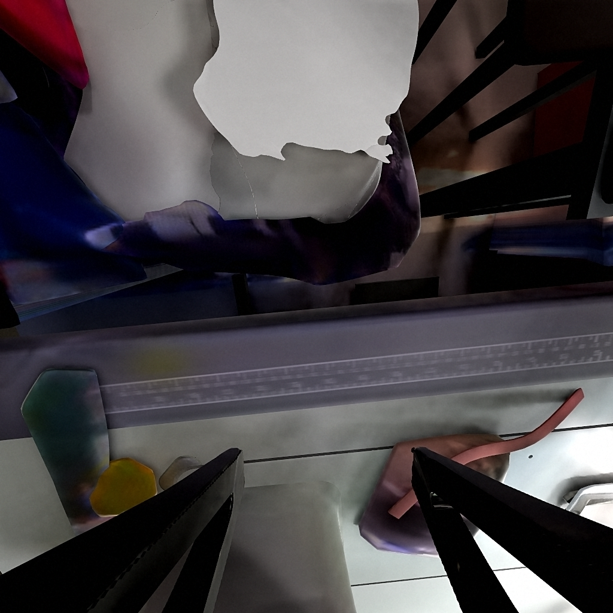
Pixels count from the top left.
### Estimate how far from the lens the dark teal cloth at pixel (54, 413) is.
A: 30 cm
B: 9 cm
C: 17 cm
C

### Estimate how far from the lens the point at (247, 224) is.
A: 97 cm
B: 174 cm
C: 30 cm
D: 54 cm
C

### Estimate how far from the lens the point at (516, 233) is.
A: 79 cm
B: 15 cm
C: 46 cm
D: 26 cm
A

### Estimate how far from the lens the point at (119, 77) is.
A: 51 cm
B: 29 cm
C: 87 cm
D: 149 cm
B

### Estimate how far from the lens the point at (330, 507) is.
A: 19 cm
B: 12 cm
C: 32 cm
A

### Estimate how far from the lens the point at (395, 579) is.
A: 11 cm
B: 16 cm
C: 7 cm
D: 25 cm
D

